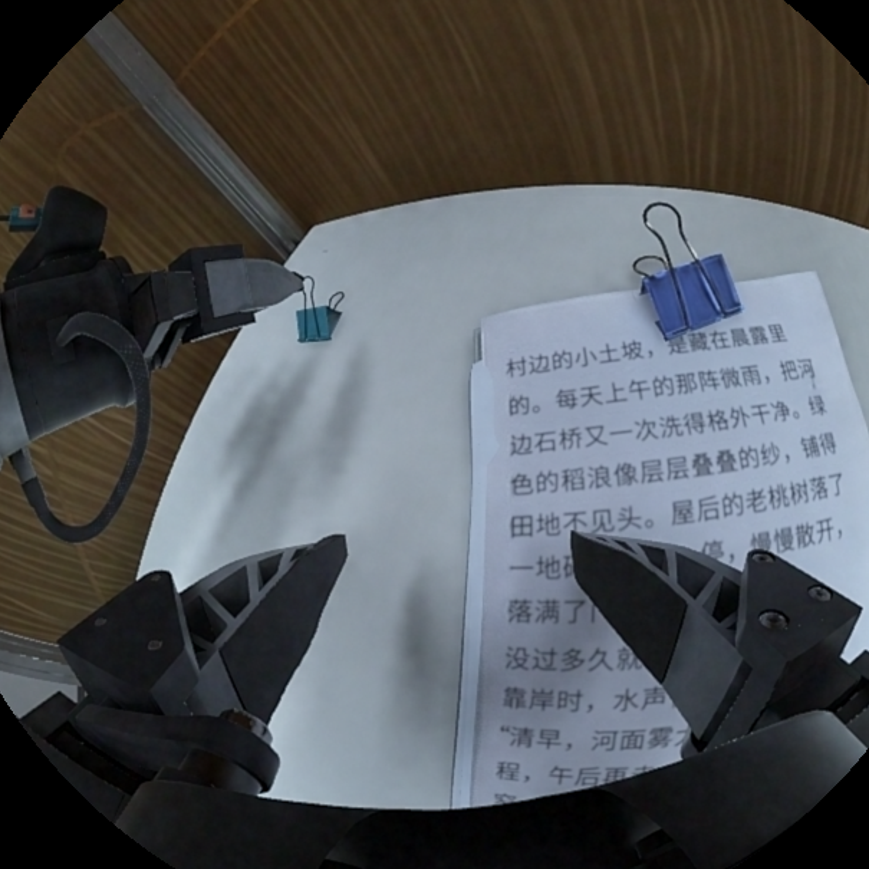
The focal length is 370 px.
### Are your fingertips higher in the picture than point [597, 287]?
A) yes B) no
B

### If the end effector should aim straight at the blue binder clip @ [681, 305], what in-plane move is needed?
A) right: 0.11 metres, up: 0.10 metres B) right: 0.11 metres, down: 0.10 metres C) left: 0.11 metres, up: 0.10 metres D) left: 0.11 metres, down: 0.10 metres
A

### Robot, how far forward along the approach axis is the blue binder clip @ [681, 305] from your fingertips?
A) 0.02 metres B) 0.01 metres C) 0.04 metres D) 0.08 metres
C

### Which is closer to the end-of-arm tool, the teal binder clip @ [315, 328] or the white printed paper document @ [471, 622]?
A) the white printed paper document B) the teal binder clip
A

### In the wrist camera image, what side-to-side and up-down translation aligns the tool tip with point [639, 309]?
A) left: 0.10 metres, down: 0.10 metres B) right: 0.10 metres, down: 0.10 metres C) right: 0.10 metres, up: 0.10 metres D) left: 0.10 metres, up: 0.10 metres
C

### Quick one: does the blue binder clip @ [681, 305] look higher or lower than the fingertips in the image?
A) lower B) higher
B

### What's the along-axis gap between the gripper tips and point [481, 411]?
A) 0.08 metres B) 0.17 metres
A

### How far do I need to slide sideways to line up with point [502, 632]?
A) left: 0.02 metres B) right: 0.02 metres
B

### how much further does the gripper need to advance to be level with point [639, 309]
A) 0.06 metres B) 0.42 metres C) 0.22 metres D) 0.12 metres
A

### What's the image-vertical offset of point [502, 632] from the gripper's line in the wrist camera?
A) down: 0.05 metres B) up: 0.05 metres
A

